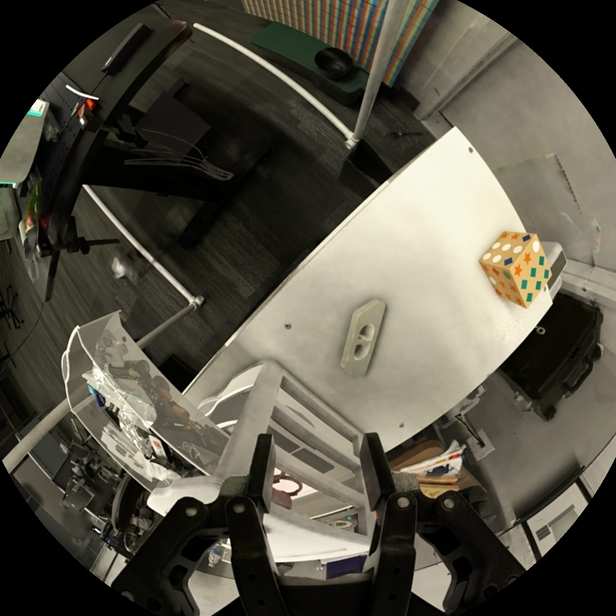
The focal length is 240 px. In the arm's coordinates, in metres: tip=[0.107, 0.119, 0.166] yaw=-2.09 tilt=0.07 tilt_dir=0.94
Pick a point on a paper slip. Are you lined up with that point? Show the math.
Paper slip: at (153, 467)
Where the gripper would land: (322, 329)
Offset right in the picture ≈ -0.170 m
Offset up in the picture ≈ -0.110 m
Picture right, in the arm's axes = (cos(yaw), sin(yaw)) = (cos(-2.09), sin(-2.09)) = (-0.496, -0.868)
Picture up, in the arm's axes = (-sin(yaw), cos(yaw)) = (0.868, -0.496)
Move = offset right × picture right + offset up × picture up = -0.170 × (-0.496, -0.868) + (-0.110) × (0.868, -0.496) = (-0.011, 0.202) m
Target = tip + move = (0.107, 0.119) + (-0.011, 0.202) = (0.096, 0.321) m
Distance to move = √((-0.011)² + 0.202²) = 0.202 m
Lined up (within 0.02 m)? 0.202 ≥ 0.02, so no
